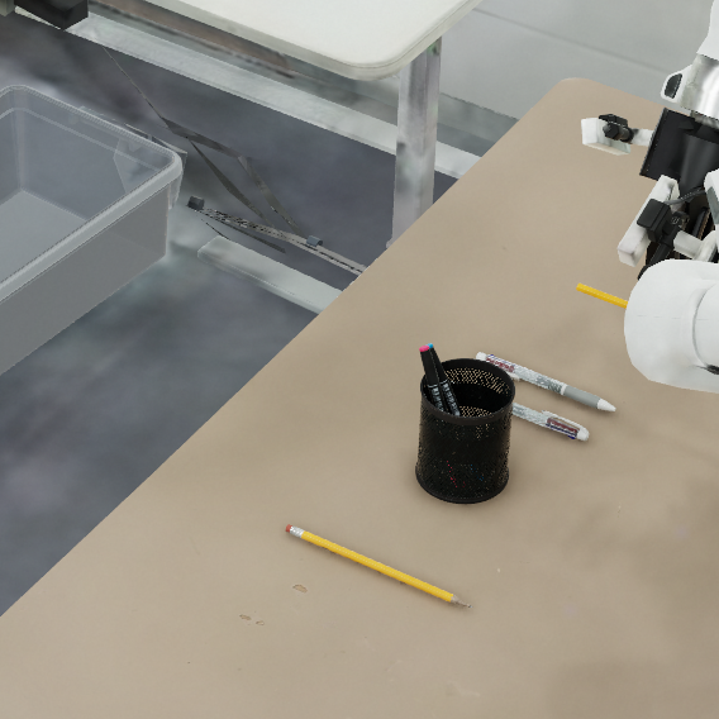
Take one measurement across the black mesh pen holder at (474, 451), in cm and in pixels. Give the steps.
True size ≈ 12.7 cm
Opposite edges: (460, 503), (469, 358)
Size in the image = √((469 - 460)² + (503 - 358)²) = 145 px
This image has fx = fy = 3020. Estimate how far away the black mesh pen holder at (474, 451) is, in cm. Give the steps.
Depth = focal length · true size / size in the image = 3020 · 12.7 / 145 = 264.5 cm
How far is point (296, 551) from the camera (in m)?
2.578
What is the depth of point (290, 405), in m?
2.731
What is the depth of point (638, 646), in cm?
249.6
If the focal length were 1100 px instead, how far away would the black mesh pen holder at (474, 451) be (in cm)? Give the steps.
Depth = focal length · true size / size in the image = 1100 · 12.7 / 145 = 96.3 cm
